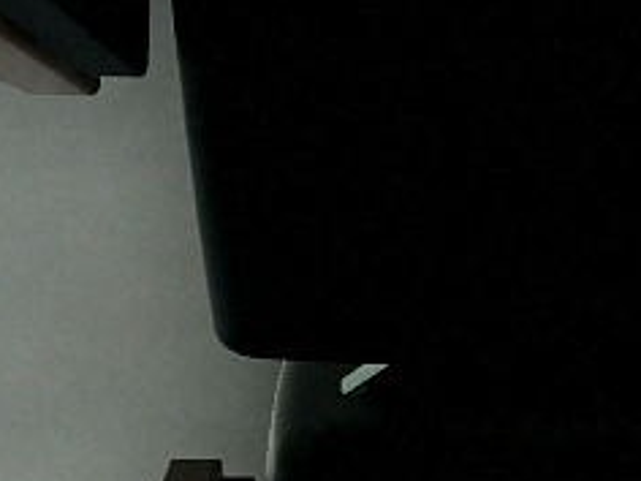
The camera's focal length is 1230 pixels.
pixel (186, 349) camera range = 11 cm
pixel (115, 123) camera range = 10 cm
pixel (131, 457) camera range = 12 cm
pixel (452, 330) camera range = 7 cm
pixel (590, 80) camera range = 6 cm
